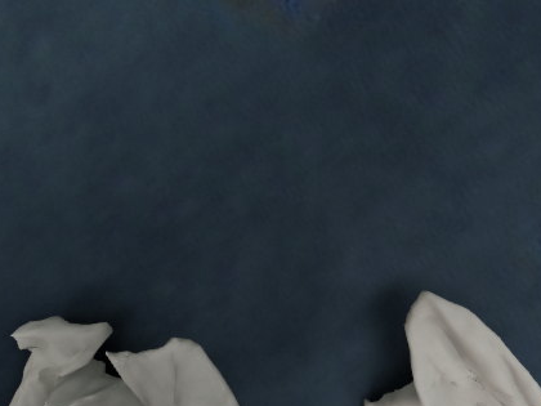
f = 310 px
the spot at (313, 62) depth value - 18 cm
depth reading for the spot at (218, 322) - 15 cm
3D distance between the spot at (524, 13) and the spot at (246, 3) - 15 cm
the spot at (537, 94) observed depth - 20 cm
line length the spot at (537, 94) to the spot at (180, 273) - 21 cm
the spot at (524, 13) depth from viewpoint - 21 cm
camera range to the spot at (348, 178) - 17 cm
